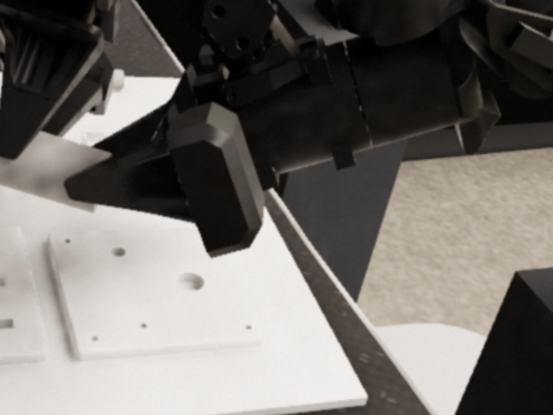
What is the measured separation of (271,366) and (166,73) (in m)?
0.373

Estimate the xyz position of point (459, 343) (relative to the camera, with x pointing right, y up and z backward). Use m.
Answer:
(0.271, -0.202, -1.444)

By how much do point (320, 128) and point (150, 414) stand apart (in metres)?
0.175

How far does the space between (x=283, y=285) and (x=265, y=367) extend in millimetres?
81

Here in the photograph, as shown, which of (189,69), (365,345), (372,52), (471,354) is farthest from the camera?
(471,354)

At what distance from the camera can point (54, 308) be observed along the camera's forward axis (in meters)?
0.573

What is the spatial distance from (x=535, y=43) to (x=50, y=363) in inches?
11.88

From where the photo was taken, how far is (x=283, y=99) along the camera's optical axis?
19.19 inches

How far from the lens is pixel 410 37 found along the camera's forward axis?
45.8 cm

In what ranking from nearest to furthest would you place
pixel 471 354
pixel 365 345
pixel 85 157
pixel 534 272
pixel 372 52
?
pixel 372 52, pixel 85 157, pixel 365 345, pixel 534 272, pixel 471 354

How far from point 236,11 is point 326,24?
0.596 metres

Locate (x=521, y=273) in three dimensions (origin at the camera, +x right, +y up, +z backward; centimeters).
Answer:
(18.0, -4.8, -71.8)

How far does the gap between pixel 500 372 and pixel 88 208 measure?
369 millimetres

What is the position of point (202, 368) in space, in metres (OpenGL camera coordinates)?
(-0.042, -0.091, -0.555)

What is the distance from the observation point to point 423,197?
2.360 meters

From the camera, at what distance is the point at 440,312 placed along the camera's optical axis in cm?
199.1

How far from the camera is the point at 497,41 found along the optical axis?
1.516 feet

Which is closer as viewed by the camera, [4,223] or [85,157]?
[85,157]

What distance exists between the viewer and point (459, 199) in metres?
2.390

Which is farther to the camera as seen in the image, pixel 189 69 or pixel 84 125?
pixel 84 125

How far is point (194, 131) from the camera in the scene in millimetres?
426

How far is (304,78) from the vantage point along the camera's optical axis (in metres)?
0.488
